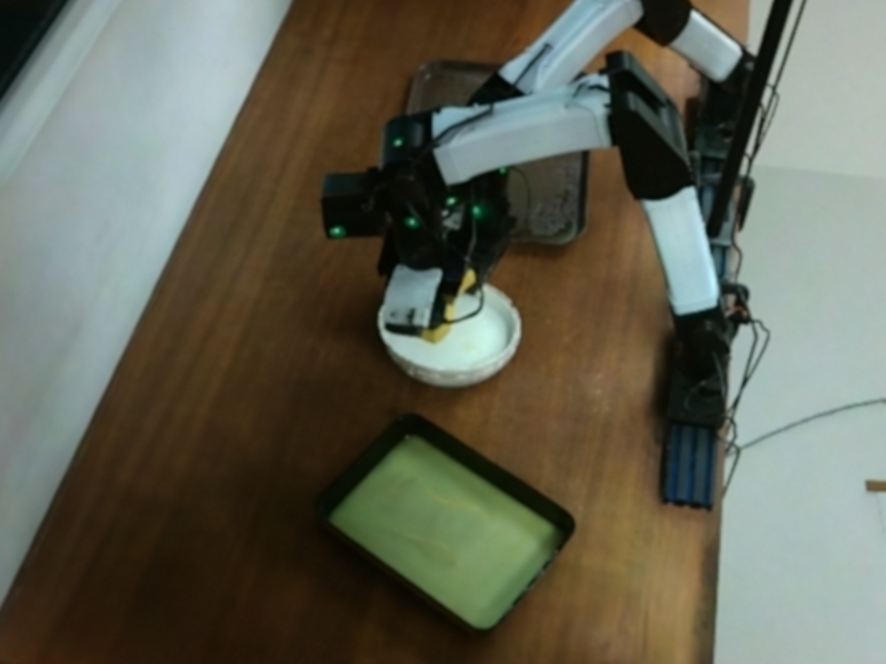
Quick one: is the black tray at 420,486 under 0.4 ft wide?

No.

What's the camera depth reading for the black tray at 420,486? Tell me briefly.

Looks like 4.2 ft.

